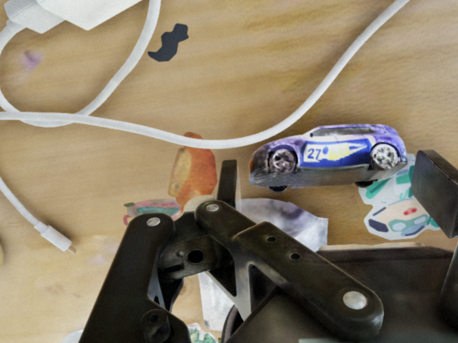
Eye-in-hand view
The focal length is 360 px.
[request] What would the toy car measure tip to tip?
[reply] 7 cm
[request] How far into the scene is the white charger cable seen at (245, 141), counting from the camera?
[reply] 15 cm
